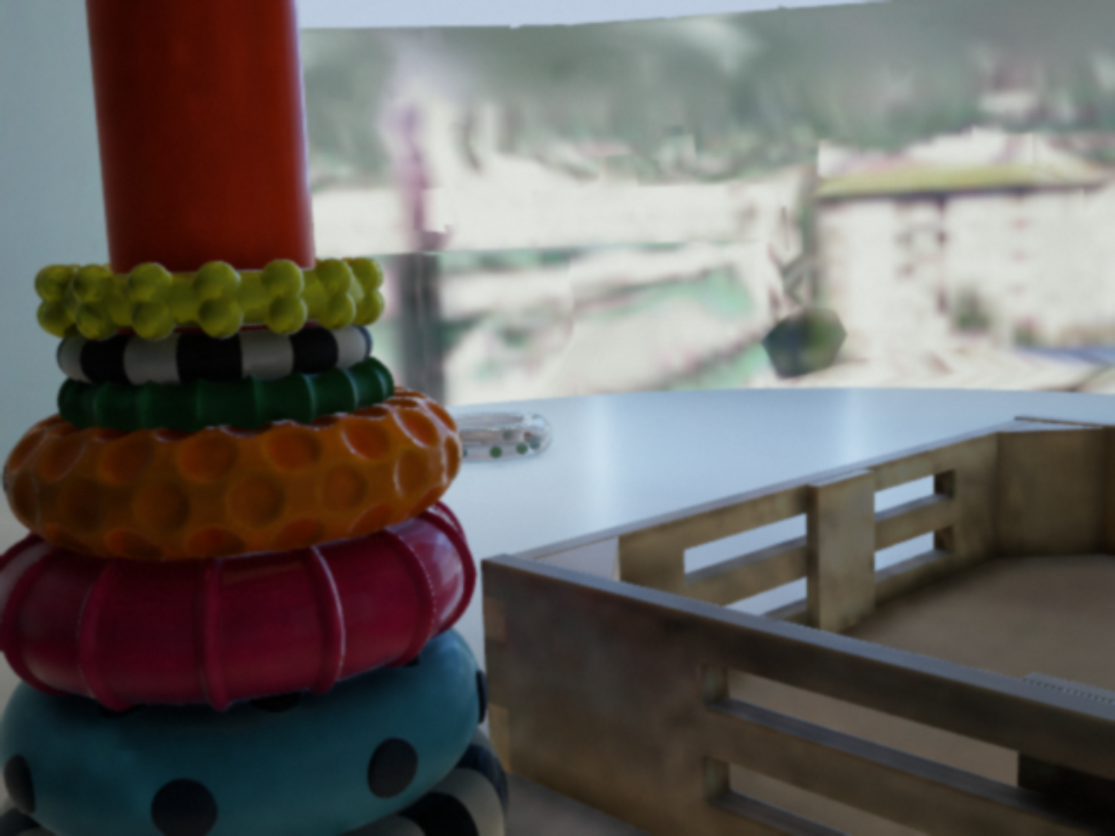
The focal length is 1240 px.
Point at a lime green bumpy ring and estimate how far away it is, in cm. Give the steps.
Position in the image: (155, 310)
Opposite edges: (40, 303), (383, 294)
Size in the image = sqrt((383 - 40)^2 + (303 - 294)^2) = 343 px
Physical size: about 6.2 cm
Distance = focal length * physical size / size in the image = 1240 * 6.2 / 343 = 22.4 cm
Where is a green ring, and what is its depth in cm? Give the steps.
Position in the image: (135, 403)
Opposite edges: (59, 410), (393, 387)
Size in the image = sqrt((393 - 59)^2 + (410 - 387)^2) = 335 px
Physical size: about 6.2 cm
Distance = focal length * physical size / size in the image = 1240 * 6.2 / 335 = 22.9 cm
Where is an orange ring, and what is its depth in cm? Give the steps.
Position in the image: (250, 502)
Opposite edges: (5, 495), (461, 460)
Size in the image = sqrt((461 - 5)^2 + (495 - 460)^2) = 457 px
Physical size: about 8.3 cm
Distance = focal length * physical size / size in the image = 1240 * 8.3 / 457 = 22.5 cm
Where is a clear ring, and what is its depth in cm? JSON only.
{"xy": [490, 444], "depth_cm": 72.1}
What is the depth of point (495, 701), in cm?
30.8
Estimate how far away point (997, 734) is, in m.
0.207
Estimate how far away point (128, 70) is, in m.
0.223
